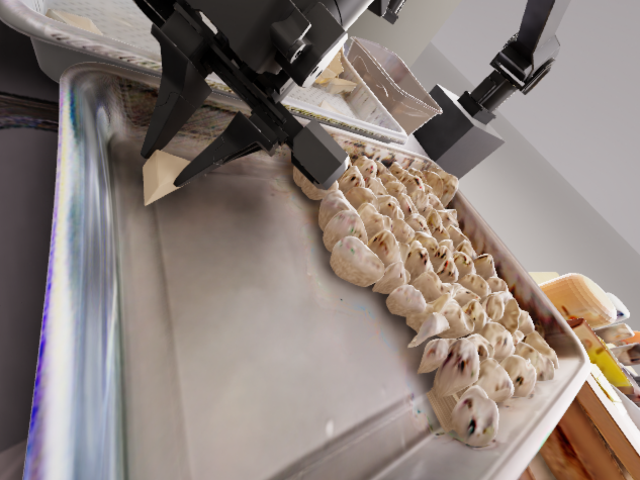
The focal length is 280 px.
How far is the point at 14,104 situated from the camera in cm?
19.3

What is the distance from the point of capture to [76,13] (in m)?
0.277

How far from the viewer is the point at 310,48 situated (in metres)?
0.129

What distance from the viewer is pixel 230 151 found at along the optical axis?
0.621ft

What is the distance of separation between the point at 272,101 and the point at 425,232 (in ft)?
0.783

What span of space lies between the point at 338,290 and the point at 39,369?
201 millimetres

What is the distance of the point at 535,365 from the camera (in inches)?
12.13

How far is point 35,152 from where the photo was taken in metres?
0.183

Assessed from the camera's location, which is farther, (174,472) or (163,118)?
(163,118)

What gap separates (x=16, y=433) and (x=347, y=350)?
191mm

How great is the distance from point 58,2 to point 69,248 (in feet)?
1.075

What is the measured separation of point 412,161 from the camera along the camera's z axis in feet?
1.480

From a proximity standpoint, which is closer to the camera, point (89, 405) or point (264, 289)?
point (89, 405)

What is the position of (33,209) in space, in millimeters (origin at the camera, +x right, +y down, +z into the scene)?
(-178, -19, 163)

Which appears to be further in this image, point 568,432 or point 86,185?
point 568,432

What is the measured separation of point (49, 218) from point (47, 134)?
77 millimetres

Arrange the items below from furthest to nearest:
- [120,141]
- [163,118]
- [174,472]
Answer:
[120,141] > [163,118] > [174,472]

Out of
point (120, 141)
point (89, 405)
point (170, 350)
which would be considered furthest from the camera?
point (120, 141)

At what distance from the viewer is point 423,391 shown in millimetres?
246

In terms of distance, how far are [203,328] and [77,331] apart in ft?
0.244

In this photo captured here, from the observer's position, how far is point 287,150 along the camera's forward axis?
1.037 ft

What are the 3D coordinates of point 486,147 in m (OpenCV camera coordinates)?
(0.358, -0.202, 0.645)

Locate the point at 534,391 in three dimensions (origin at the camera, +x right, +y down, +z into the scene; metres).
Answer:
(0.198, 0.142, 0.280)
